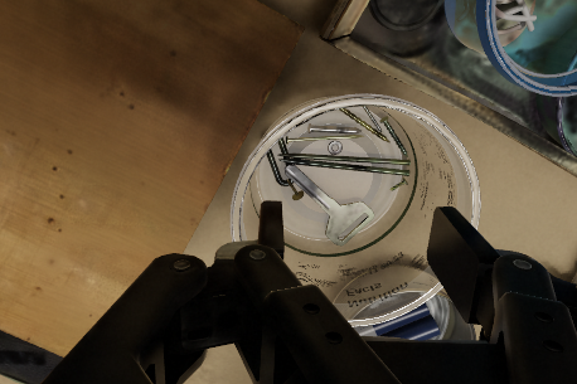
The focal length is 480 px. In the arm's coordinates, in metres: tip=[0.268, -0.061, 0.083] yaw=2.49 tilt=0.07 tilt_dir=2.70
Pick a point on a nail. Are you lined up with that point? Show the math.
Nail: at (294, 155)
Spot straight below the gripper: (308, 144)
Error right in the picture ≈ -0.009 m
Error up in the picture ≈ -0.005 m
Picture right, in the arm's axes = (cos(yaw), sin(yaw)) = (cos(2.49), sin(2.49)) = (-0.795, 0.606)
Picture up, in the arm's axes = (-sin(yaw), cos(yaw)) = (-0.606, -0.795)
Move = error right × picture right + error up × picture up = -0.009 × (-0.795, 0.606) + (-0.005) × (-0.606, -0.795) = (0.010, -0.001) m
Goal = tip + move = (0.268, -0.061) + (0.010, -0.001) = (0.278, -0.062) m
Distance to move = √(0.010² + (-0.001)²) = 0.010 m
Lined up (within 0.02 m)? 0.010 < 0.02, so yes
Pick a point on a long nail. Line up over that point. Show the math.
Long nail: at (369, 168)
Spot straight below the gripper: (308, 144)
Error right in the picture ≈ 0.036 m
Error up in the picture ≈ -0.013 m
Picture right, in the arm's axes = (cos(yaw), sin(yaw)) = (cos(2.49), sin(2.49)) = (-0.795, 0.606)
Picture up, in the arm's axes = (-sin(yaw), cos(yaw)) = (-0.606, -0.795)
Move = error right × picture right + error up × picture up = 0.036 × (-0.795, 0.606) + (-0.013) × (-0.606, -0.795) = (-0.021, 0.032) m
Goal = tip + move = (0.268, -0.061) + (-0.021, 0.032) = (0.247, -0.029) m
Distance to move = √((-0.021)² + 0.032²) = 0.038 m
Already lined up (within 0.02 m)? 0.038 ≥ 0.02, so no
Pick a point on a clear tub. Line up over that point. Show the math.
Clear tub: at (376, 288)
Spot straight below the gripper: (308, 144)
Error right in the picture ≈ 0.034 m
Error up in the picture ≈ -0.067 m
Picture right, in the arm's axes = (cos(yaw), sin(yaw)) = (cos(2.49), sin(2.49)) = (-0.795, 0.606)
Picture up, in the arm's axes = (-sin(yaw), cos(yaw)) = (-0.606, -0.795)
Move = error right × picture right + error up × picture up = 0.034 × (-0.795, 0.606) + (-0.067) × (-0.606, -0.795) = (0.014, 0.074) m
Goal = tip + move = (0.268, -0.061) + (0.014, 0.074) = (0.282, 0.013) m
Distance to move = √(0.014² + 0.074²) = 0.075 m
Already lined up (within 0.02 m)? 0.075 ≥ 0.02, so no
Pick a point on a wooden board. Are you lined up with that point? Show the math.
Wooden board: at (130, 98)
Spot straight below the gripper: (308, 144)
Error right in the picture ≈ -0.096 m
Error up in the picture ≈ 0.026 m
Picture right, in the arm's axes = (cos(yaw), sin(yaw)) = (cos(2.49), sin(2.49)) = (-0.795, 0.606)
Picture up, in the arm's axes = (-sin(yaw), cos(yaw)) = (-0.606, -0.795)
Move = error right × picture right + error up × picture up = -0.096 × (-0.795, 0.606) + 0.026 × (-0.606, -0.795) = (0.061, -0.079) m
Goal = tip + move = (0.268, -0.061) + (0.061, -0.079) = (0.329, -0.140) m
Distance to move = √(0.061² + (-0.079)²) = 0.100 m
Lined up (within 0.02 m)? 0.100 ≥ 0.02, so no
